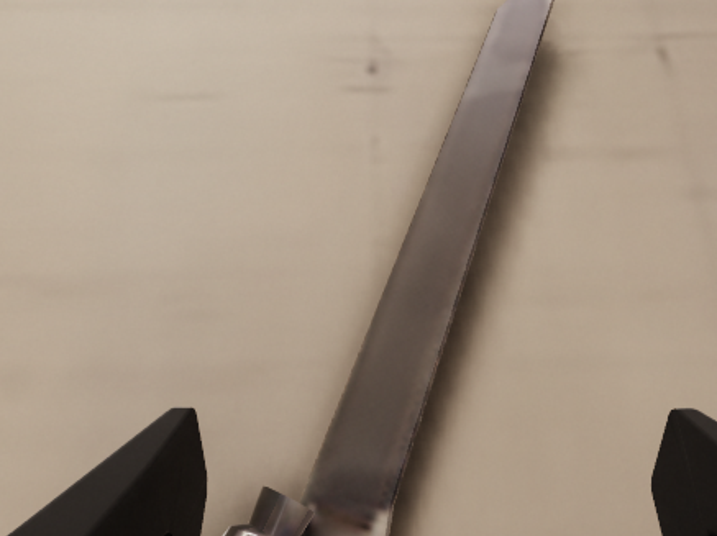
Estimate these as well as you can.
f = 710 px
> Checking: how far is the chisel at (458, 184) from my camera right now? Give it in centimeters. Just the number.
20.2
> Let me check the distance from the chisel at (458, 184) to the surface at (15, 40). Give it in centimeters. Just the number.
15.6
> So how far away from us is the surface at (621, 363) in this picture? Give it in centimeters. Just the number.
18.7
